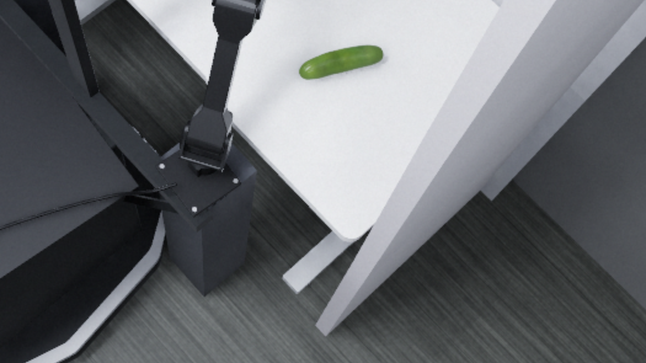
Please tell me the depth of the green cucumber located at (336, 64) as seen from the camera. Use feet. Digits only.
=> 6.0
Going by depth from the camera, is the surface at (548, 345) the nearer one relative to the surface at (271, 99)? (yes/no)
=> No
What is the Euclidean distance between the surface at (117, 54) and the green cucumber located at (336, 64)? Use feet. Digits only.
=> 3.4
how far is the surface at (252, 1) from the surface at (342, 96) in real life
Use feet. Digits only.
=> 1.3
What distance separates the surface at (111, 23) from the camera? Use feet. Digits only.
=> 8.8
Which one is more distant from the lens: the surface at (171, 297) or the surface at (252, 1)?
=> surface at (171, 297)
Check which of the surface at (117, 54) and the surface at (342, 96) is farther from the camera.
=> surface at (117, 54)
